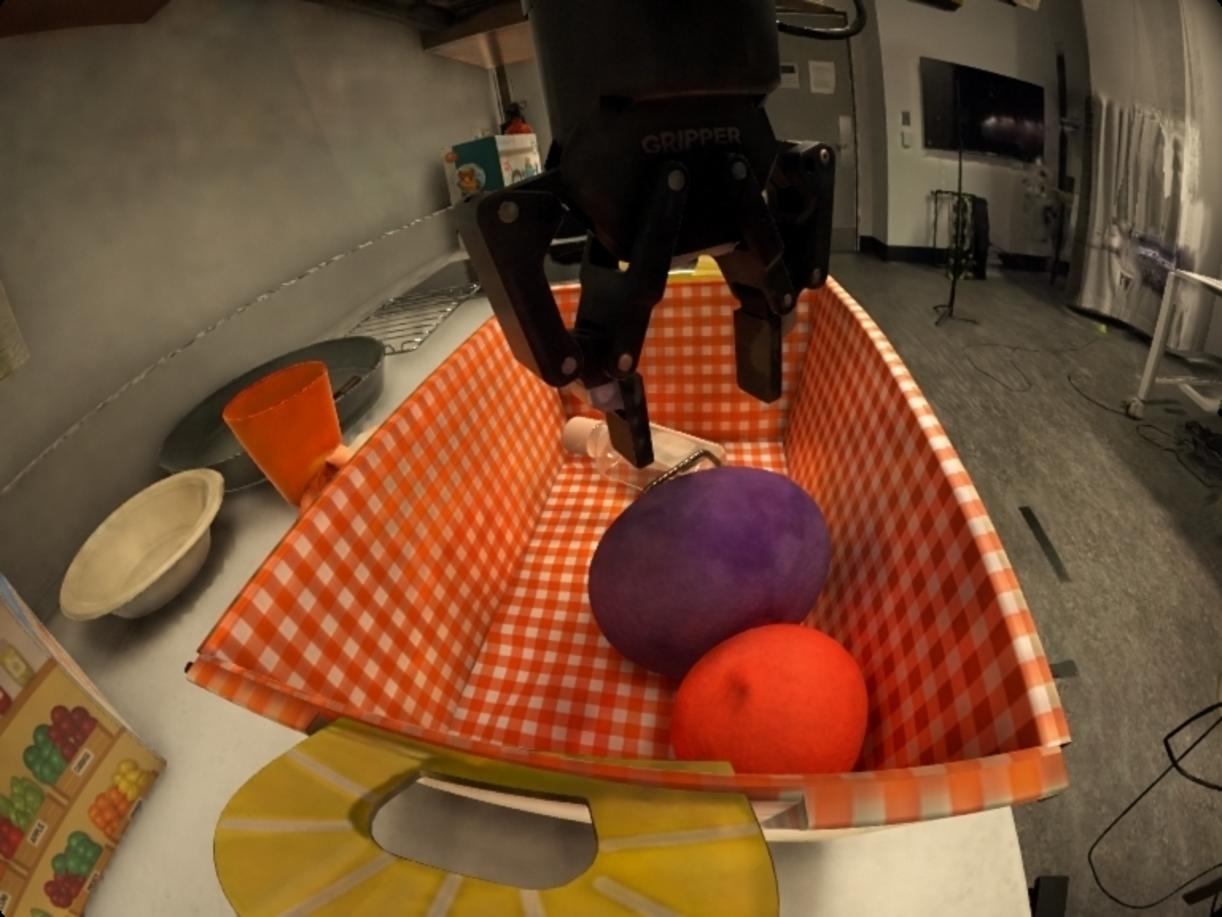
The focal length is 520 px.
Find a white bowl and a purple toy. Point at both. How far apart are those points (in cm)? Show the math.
White bowl: pixel (174, 522), depth ≈ 30.4 cm
Purple toy: pixel (649, 562), depth ≈ 14.4 cm
Offset in the image plane ≈ 34.9 cm
Depth offset = 30.4 − 14.4 = 16.0 cm
Distance = √(offset in the image plane² + depth offset²) = √(34.9² + 16.0²) = 38.4 cm
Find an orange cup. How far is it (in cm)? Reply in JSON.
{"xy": [279, 432], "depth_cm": 27.5}
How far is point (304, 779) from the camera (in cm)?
6.2
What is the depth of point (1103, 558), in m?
1.074
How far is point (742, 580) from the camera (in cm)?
13.7
